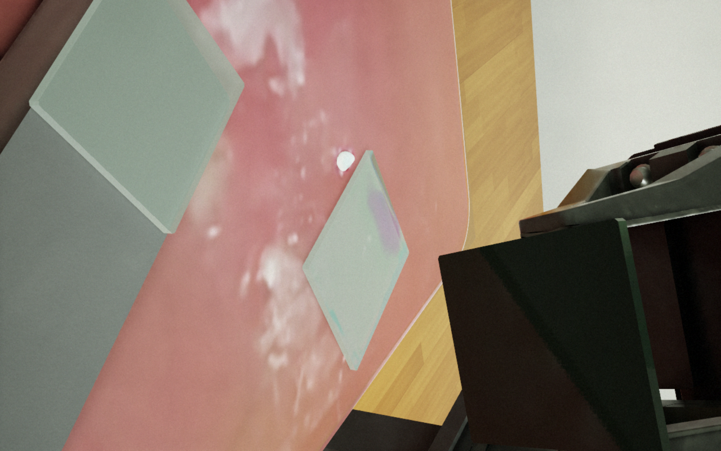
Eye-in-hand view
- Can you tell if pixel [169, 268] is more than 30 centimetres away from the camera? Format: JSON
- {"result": false}
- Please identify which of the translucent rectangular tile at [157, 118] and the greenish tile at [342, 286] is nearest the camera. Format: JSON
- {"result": "translucent rectangular tile"}
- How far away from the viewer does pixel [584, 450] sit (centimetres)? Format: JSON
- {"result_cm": 16.7}
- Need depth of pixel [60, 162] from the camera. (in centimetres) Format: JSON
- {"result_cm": 16.8}
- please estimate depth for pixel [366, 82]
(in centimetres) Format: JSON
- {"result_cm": 34.5}
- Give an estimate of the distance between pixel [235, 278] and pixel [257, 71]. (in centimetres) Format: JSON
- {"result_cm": 7.4}
